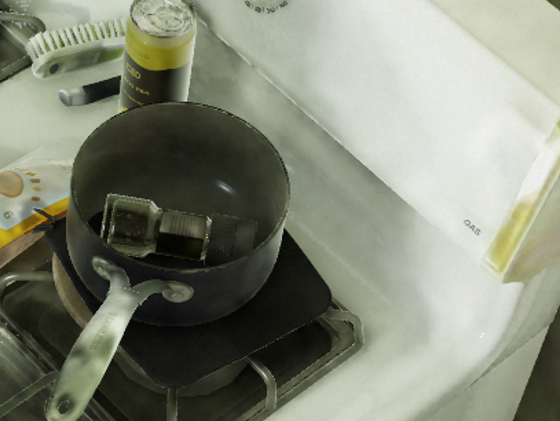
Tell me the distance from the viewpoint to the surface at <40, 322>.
1.68 meters

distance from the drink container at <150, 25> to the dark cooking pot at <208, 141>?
0.10 meters

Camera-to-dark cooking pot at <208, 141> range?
1.66 meters

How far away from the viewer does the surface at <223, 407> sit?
1.65 meters

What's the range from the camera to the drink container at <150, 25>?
1.67 meters

